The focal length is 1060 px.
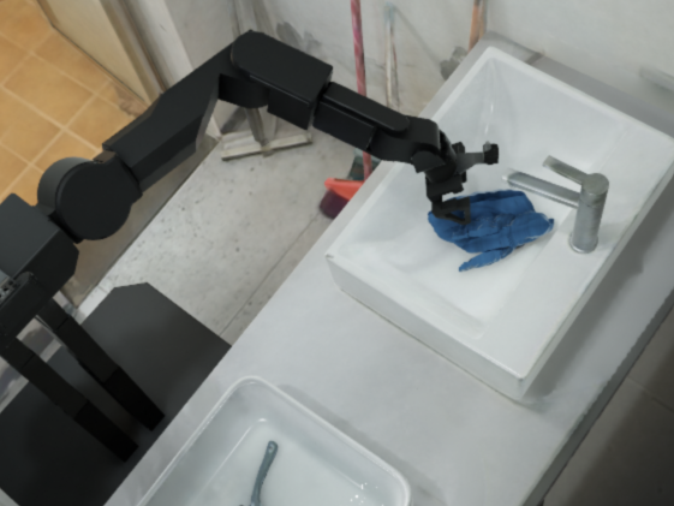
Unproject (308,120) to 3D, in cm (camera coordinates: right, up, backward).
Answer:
(-4.8, 22.1, -176.7)

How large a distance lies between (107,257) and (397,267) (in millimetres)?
1316

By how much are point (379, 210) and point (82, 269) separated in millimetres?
1338

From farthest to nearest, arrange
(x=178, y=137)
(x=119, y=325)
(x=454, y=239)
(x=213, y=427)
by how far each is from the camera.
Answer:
(x=119, y=325) → (x=454, y=239) → (x=213, y=427) → (x=178, y=137)

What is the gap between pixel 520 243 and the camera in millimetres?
1937

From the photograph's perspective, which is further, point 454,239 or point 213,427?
point 454,239

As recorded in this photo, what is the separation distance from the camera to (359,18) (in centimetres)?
229.4

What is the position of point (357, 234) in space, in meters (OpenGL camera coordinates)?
(0.037, 0.033, -1.908)

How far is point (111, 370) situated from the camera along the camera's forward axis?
7.219 ft

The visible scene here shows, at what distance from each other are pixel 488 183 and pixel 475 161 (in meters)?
0.22

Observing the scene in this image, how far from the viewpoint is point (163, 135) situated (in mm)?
1679

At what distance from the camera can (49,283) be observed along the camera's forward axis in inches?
64.01

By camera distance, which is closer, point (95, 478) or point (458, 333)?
point (458, 333)

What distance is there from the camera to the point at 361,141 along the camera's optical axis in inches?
69.83

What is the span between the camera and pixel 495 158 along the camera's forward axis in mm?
1804

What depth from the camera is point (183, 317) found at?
8.647 ft

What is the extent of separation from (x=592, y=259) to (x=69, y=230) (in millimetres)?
871
